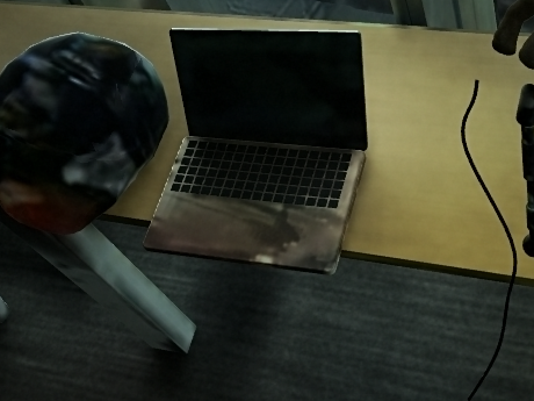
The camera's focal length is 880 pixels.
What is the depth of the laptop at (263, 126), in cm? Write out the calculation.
Physical size ≈ 37.4 cm
Edge pixels: (246, 263), (276, 29)
Size in the image = sqrt((276 - 246)^2 + (263 - 29)^2) = 236 px
Distance = focal length * physical size / size in the image = 880 * 37.4 / 236 = 139.5 cm
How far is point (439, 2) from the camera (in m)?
1.702
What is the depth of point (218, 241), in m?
1.425
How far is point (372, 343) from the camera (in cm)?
209.2
